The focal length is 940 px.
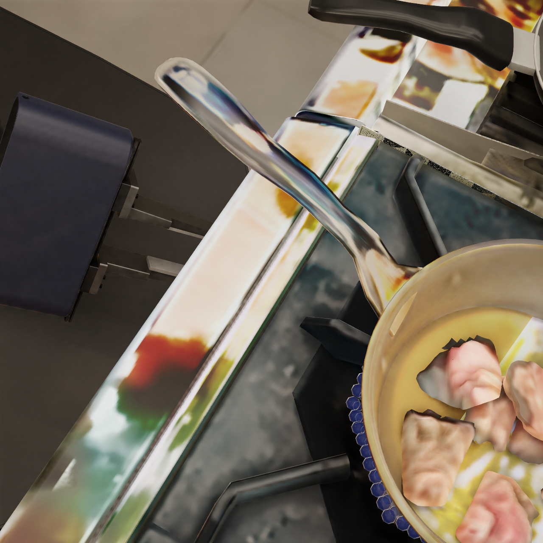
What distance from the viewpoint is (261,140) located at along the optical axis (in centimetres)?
51.7

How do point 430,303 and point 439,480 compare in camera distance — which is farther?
point 430,303

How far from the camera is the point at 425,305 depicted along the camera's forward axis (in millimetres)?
541

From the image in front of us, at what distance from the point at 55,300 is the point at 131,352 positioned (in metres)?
0.136

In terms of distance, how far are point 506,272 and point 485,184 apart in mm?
145

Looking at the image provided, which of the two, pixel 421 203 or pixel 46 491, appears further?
pixel 421 203

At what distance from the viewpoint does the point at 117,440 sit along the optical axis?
1.827 feet

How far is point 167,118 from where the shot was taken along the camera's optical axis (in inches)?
45.83

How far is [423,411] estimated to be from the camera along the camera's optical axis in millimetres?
538

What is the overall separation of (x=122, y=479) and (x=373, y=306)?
17.4 centimetres

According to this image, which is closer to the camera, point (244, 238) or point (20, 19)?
point (244, 238)

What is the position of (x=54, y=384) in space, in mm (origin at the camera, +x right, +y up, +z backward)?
(-231, -120, -1001)

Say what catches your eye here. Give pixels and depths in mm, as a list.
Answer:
- meat chunk (426,452): 516 mm

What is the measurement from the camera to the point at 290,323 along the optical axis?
589 millimetres

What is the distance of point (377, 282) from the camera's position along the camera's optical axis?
1.679ft

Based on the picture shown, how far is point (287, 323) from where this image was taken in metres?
0.589

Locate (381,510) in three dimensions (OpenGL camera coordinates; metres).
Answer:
(0.066, -0.144, -0.569)

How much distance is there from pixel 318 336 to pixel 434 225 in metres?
0.103
